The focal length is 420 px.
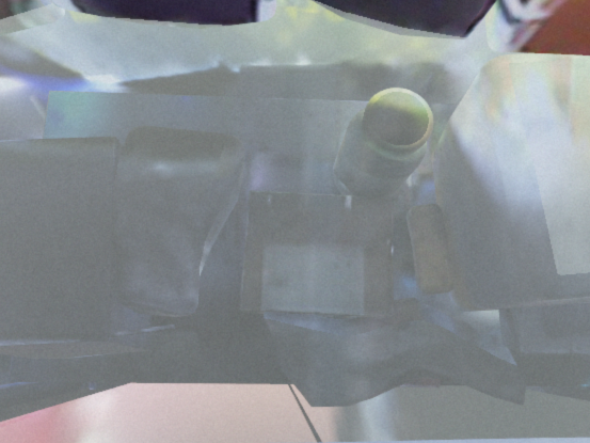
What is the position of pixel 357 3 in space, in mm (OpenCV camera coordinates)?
(36, -124, 256)

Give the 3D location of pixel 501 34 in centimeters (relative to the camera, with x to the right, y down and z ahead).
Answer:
(11.3, -10.1, 24.4)

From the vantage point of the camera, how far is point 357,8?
259mm

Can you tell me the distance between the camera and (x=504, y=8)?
0.786 ft

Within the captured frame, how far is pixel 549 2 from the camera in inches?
8.59

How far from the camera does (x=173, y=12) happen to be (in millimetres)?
246

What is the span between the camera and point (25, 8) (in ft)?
0.813

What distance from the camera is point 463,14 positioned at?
0.248 metres

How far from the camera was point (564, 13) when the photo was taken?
0.225 meters

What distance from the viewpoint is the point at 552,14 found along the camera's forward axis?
0.226m

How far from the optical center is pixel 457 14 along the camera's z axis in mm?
249
